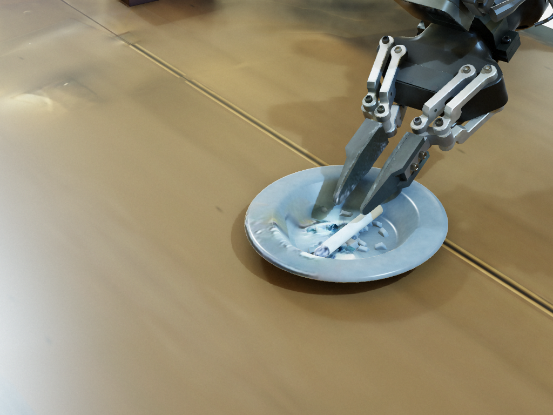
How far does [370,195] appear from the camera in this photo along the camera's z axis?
63.4cm

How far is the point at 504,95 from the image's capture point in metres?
0.66

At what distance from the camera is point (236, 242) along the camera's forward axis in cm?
65.1

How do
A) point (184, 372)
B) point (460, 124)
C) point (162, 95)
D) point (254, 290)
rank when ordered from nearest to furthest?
point (184, 372) → point (254, 290) → point (460, 124) → point (162, 95)

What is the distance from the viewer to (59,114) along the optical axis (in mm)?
803

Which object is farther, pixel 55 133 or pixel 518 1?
pixel 55 133

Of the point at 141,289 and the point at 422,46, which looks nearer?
the point at 141,289

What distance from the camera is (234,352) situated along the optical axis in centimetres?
56.5

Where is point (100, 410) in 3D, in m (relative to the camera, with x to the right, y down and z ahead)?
(-0.091, 0.105, 0.531)

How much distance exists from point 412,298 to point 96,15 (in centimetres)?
50.0

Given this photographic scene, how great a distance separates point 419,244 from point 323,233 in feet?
0.23

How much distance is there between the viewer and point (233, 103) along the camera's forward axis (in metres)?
0.81

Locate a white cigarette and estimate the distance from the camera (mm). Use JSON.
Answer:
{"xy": [334, 245], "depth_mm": 629}

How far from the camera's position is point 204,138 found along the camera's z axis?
2.505 feet

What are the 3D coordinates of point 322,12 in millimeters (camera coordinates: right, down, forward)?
(43, -181, 953)

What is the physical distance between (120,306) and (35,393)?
0.260 ft

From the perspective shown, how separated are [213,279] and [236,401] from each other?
0.347ft

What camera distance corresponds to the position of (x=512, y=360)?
0.55 meters
